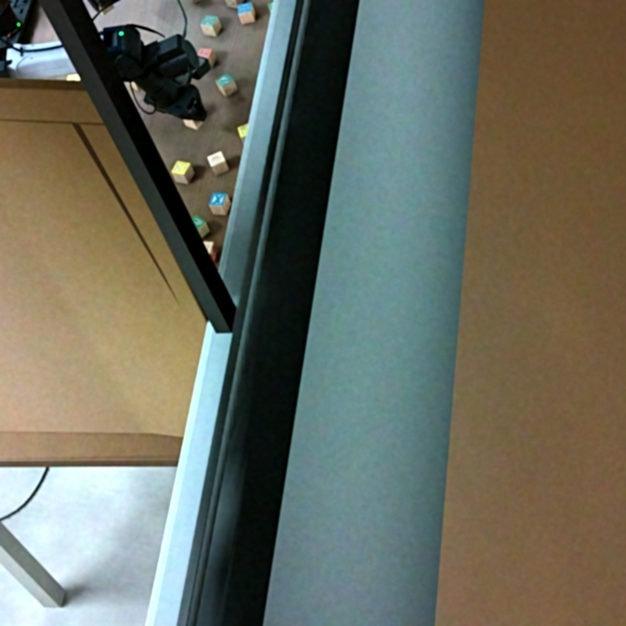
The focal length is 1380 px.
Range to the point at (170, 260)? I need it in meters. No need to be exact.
2.0
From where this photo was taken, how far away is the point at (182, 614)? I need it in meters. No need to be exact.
1.8
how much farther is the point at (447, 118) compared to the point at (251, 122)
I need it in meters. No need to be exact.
0.9
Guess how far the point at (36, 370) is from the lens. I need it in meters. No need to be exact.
2.3
